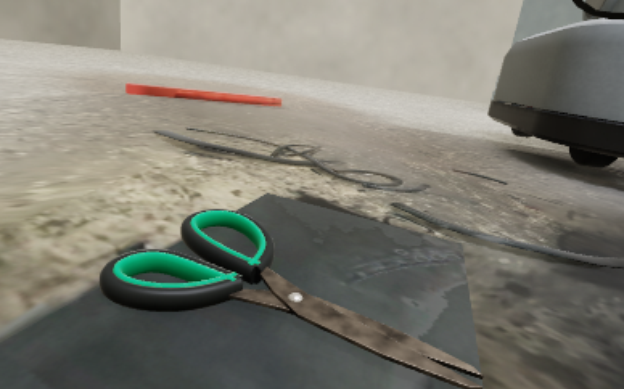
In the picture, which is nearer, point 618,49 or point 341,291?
point 341,291

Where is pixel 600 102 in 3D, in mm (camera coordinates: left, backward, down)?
(-458, -576, -147)

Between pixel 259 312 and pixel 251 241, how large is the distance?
7.5cm

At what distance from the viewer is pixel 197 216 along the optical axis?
0.25 metres

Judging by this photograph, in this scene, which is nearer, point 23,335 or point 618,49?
point 23,335

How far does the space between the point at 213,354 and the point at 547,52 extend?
797 mm

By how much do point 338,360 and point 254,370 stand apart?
1.39 inches

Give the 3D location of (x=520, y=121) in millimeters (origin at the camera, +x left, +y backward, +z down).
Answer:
(-433, -762, -153)

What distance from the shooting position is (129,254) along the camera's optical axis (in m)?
0.20

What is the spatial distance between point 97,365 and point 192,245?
8.8cm

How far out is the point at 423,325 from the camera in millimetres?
192

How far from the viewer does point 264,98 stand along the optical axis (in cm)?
103.7

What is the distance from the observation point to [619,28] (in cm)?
55.6

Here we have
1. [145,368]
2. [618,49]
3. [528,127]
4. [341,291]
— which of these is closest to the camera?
[145,368]

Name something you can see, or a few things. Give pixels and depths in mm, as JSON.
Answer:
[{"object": "red rod", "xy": [139, 90], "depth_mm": 910}, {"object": "green handled scissors", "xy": [325, 315], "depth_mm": 176}]

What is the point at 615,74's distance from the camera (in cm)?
55.7

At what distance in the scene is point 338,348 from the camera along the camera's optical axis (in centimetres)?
17.0

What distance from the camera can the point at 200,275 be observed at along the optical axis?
0.644ft
